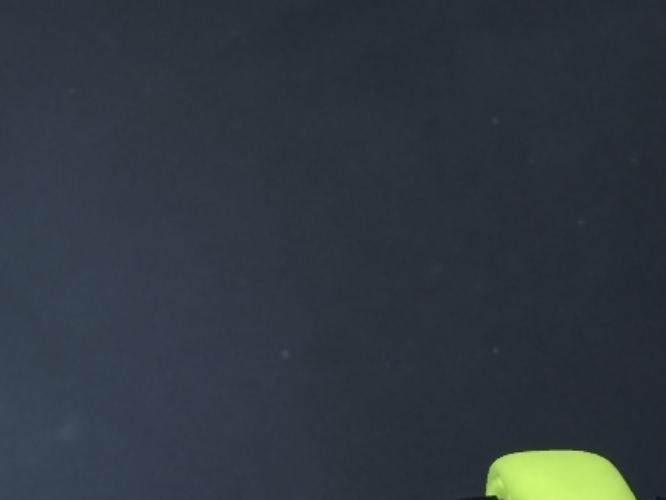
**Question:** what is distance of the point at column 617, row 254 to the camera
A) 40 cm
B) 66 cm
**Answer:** A

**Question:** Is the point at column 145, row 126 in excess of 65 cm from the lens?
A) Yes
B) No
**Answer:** B

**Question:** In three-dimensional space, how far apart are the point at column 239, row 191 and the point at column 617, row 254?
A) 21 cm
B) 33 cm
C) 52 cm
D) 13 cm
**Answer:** D

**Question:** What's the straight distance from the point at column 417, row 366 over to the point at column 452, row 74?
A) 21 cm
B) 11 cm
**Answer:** B

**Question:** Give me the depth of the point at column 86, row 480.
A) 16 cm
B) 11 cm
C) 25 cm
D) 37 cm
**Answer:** D

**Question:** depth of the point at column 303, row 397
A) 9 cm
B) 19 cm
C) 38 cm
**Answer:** C

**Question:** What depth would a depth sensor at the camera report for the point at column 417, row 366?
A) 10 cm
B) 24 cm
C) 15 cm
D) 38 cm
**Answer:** D

